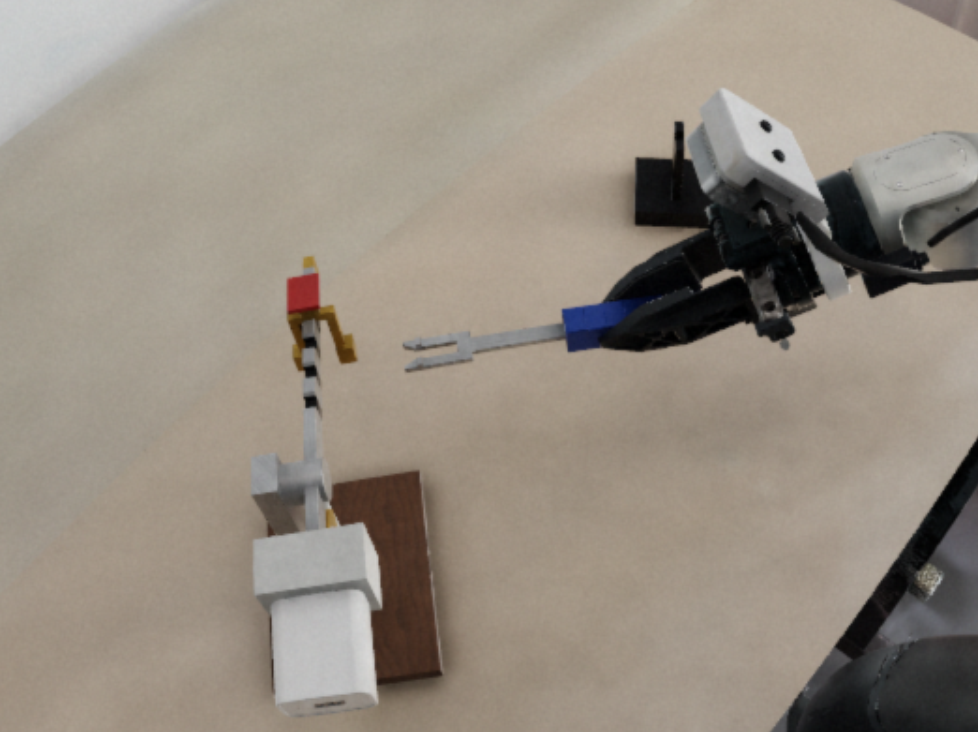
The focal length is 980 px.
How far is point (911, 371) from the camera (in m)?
0.588
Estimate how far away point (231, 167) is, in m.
0.705
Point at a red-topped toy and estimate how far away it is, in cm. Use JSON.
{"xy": [298, 306], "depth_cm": 45.3}
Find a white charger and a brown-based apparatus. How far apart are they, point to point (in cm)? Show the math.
White charger: pixel (325, 628), depth ≈ 38.6 cm
Brown-based apparatus: pixel (349, 527), depth ≈ 40.2 cm
Offset in the image plane ≈ 4.1 cm
Depth offset = 40.2 - 38.6 = 1.6 cm
Straight-line distance = √(offset in the image plane² + depth offset²) = √(4.1² + 1.6²) = 4.4 cm
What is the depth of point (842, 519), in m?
0.541
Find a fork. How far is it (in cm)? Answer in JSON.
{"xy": [577, 332], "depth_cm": 47.1}
